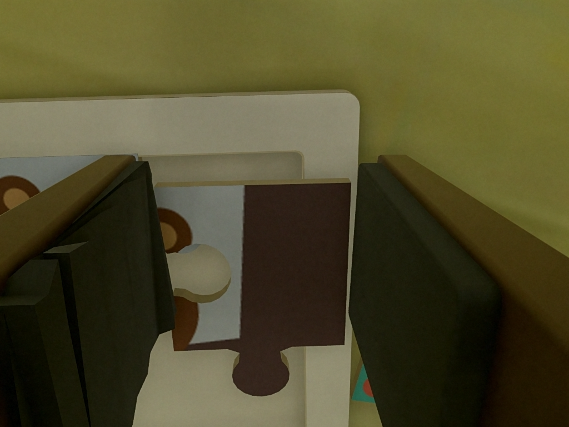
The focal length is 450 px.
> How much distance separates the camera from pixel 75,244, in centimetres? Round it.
Around 4 cm.
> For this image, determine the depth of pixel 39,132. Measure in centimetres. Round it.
Close to 8 cm.
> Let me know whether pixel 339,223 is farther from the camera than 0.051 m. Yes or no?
yes
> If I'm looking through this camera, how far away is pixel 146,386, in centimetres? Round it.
Close to 10 cm.
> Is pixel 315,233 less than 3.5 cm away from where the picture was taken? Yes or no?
no
